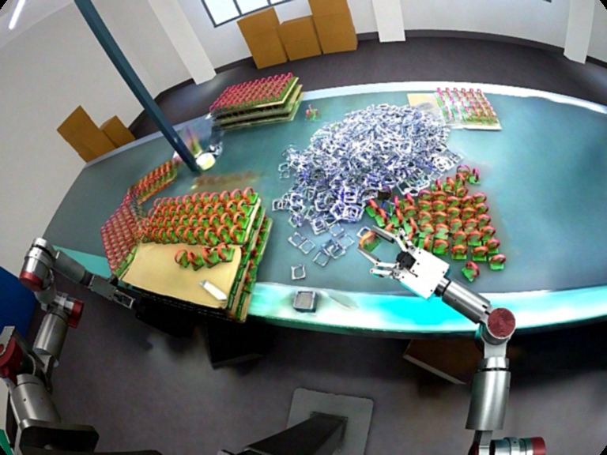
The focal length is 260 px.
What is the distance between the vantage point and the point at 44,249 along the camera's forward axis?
367mm

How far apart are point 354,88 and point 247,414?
1949 mm

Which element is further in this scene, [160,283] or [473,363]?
[473,363]

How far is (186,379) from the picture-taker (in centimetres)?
138.8

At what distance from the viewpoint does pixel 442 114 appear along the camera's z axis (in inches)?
38.44

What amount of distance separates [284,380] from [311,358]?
0.201 metres

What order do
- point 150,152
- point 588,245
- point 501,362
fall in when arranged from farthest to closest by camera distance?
1. point 150,152
2. point 588,245
3. point 501,362

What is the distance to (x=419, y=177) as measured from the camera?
80.1 centimetres

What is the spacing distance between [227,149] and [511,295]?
1376 mm

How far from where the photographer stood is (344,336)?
130.9cm

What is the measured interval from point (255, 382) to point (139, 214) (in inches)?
43.83

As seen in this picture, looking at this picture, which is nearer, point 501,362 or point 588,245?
point 501,362

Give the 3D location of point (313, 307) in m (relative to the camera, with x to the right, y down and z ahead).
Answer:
(0.027, 0.215, 0.669)

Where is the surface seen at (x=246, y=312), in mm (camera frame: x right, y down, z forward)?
(-171, 257, 739)

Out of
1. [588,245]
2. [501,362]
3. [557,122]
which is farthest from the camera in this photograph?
[557,122]

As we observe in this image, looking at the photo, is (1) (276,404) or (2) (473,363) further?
(1) (276,404)

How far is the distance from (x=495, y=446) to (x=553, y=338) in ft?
4.293

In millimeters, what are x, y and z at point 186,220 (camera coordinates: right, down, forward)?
(-419, -24, 862)

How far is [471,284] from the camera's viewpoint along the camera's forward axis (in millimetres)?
592

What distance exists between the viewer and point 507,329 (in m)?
0.328

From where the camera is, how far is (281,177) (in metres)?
1.027

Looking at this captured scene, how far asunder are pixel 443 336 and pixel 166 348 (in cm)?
178.7

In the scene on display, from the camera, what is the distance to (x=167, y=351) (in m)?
1.536
